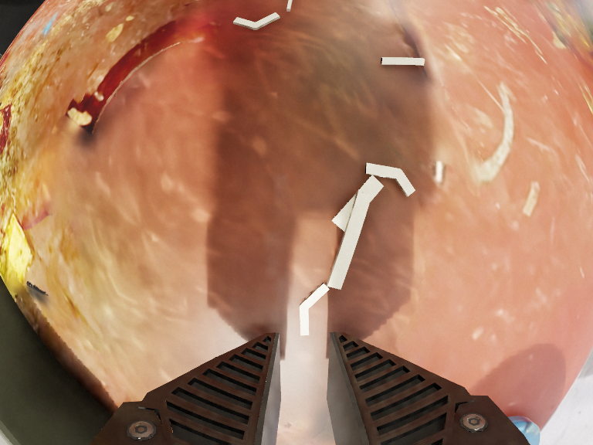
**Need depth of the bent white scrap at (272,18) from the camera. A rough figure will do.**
~10 cm.

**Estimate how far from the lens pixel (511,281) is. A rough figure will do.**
~10 cm.

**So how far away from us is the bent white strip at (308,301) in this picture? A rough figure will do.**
~9 cm.

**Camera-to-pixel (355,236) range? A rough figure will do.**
~9 cm.

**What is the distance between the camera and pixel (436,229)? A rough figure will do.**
~10 cm.

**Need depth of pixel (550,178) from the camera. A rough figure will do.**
~10 cm.

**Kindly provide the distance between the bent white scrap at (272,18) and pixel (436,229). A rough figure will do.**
~11 cm.

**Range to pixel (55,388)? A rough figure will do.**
~8 cm.

